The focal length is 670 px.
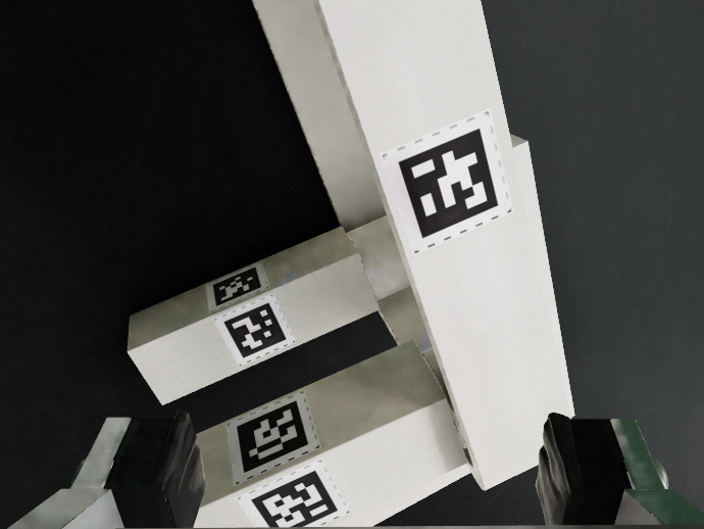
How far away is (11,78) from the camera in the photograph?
249 mm

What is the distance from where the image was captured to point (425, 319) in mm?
165

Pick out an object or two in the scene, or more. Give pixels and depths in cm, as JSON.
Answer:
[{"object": "white desk leg", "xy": [300, 293], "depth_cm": 27.7}]

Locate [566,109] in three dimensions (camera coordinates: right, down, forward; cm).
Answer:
(10.7, -7.7, 33.0)

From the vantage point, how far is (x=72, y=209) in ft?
0.894

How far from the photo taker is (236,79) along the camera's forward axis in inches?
10.77

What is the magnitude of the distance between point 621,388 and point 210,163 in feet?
0.982

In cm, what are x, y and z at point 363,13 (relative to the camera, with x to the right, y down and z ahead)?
(0.2, -4.8, 13.0)

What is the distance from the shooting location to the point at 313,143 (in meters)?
0.287

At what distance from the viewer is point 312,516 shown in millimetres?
198

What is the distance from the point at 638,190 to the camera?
0.365 meters

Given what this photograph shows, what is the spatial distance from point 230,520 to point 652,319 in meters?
0.315

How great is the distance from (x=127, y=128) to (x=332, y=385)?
0.135 m

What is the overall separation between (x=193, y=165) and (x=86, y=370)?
0.102 m

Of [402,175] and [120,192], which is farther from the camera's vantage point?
[120,192]

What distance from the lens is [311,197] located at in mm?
303

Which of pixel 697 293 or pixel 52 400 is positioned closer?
pixel 52 400

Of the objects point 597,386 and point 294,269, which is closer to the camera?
point 294,269
